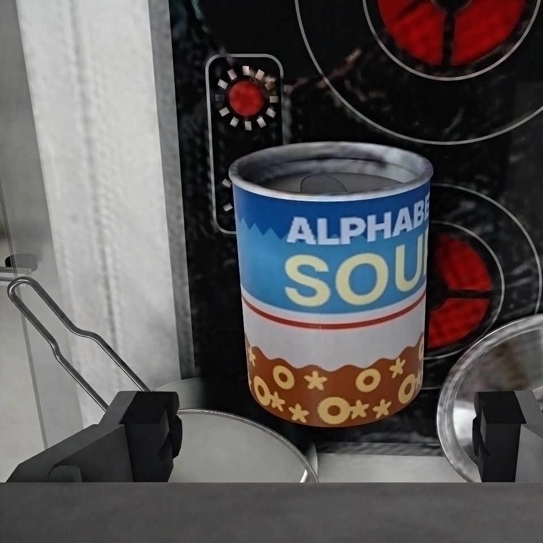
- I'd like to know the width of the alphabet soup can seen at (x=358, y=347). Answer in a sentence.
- The true width of the alphabet soup can seen at (x=358, y=347) is 6.0 cm.
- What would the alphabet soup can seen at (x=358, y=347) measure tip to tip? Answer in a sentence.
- The actual length of the alphabet soup can seen at (x=358, y=347) is close to 10.2 cm.
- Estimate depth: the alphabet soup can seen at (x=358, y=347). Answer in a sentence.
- From the viewpoint of this photo, the alphabet soup can seen at (x=358, y=347) is 21.6 cm away.
